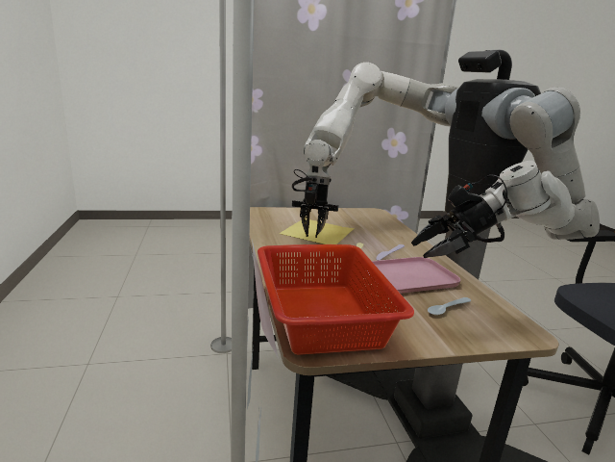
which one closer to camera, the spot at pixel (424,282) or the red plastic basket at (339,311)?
The red plastic basket at (339,311).

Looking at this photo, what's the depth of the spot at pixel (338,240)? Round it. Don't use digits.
One hundred thirty-five centimetres.

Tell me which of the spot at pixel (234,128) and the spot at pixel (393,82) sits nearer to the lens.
The spot at pixel (234,128).

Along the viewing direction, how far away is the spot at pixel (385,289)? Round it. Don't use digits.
Eighty-four centimetres.

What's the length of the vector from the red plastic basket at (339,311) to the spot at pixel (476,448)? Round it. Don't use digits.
Ninety-four centimetres.

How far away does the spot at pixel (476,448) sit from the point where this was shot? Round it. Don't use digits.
One hundred forty-four centimetres.

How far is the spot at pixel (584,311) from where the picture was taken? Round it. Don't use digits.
One hundred fifty-five centimetres.

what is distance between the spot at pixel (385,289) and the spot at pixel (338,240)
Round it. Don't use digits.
Fifty-two centimetres.

